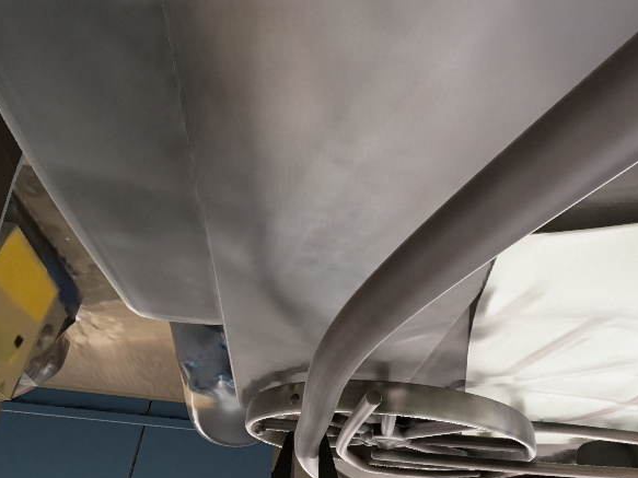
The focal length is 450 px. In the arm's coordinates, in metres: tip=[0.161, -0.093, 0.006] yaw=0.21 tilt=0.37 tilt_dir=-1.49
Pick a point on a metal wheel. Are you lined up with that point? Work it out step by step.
Metal wheel: pixel (407, 433)
Spot straight below the gripper: (319, 273)
Offset right in the image ≈ 0.047 m
Offset up in the image ≈ -0.136 m
Image right, in the arm's axes = (cos(yaw), sin(yaw)) = (cos(0.21), sin(0.21)) = (0.978, 0.208)
Image up, in the arm's axes = (-sin(yaw), cos(yaw)) = (-0.208, 0.978)
Move = offset right × image right + offset up × image up = 0.047 × (0.978, 0.208) + (-0.136) × (-0.208, 0.978) = (0.074, -0.123) m
New position = tip + move = (0.161, -0.093) + (0.074, -0.123) = (0.235, -0.216) m
Distance to move = √(0.074² + (-0.123)²) = 0.144 m
Lined up (within 0.02 m)? 0.144 ≥ 0.02, so no
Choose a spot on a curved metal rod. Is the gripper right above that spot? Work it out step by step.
Curved metal rod: pixel (352, 426)
Spot straight below the gripper: (319, 273)
Offset right in the image ≈ 0.015 m
Offset up in the image ≈ -0.084 m
Image right, in the arm's axes = (cos(yaw), sin(yaw)) = (cos(0.21), sin(0.21)) = (0.978, 0.208)
Image up, in the arm's axes = (-sin(yaw), cos(yaw)) = (-0.208, 0.978)
Move = offset right × image right + offset up × image up = 0.015 × (0.978, 0.208) + (-0.084) × (-0.208, 0.978) = (0.032, -0.079) m
New position = tip + move = (0.161, -0.093) + (0.032, -0.079) = (0.193, -0.172) m
Distance to move = √(0.032² + (-0.079)²) = 0.085 m
Lined up (within 0.02 m)? 0.085 ≥ 0.02, so no
